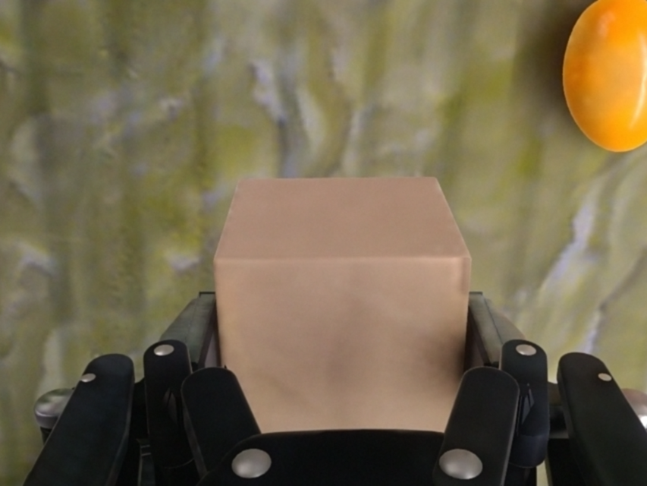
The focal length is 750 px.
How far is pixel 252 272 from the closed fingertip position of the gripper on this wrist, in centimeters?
4.4

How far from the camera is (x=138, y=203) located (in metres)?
0.38

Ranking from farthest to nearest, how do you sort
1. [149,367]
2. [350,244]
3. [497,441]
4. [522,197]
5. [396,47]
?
1. [522,197]
2. [396,47]
3. [350,244]
4. [149,367]
5. [497,441]

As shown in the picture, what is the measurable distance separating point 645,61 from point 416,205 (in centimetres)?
15.8

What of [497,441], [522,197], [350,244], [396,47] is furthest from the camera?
[522,197]

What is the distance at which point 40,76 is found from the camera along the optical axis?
359 mm

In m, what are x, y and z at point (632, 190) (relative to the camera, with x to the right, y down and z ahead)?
(0.155, -0.026, 0.379)

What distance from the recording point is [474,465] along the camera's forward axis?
0.377 feet

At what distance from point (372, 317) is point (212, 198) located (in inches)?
8.47

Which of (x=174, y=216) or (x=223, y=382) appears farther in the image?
(x=174, y=216)

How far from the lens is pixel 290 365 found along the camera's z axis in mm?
188

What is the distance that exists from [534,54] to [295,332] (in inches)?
8.95

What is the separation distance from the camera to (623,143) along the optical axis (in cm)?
33.0

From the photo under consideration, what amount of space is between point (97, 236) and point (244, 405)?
28.3 centimetres

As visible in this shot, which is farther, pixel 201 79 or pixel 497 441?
pixel 201 79

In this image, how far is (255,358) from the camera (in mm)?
187

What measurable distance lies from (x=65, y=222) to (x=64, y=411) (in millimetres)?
259

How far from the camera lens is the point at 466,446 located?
0.396 ft

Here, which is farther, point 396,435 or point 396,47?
point 396,47

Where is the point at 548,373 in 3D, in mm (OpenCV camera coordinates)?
(126, 73, 421)

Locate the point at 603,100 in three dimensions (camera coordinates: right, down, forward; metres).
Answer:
(0.118, -0.060, 0.318)

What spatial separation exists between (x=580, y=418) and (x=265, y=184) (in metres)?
0.12

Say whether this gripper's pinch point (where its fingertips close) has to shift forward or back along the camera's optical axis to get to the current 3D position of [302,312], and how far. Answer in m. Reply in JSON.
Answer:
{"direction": "back", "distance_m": 0.033}

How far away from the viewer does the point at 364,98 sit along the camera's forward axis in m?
0.36

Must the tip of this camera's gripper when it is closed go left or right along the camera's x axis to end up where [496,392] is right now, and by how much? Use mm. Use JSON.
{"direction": "right", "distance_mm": 26}

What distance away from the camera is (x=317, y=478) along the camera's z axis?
113 millimetres

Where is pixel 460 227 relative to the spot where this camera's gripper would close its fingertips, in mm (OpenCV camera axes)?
(66, -26, 173)
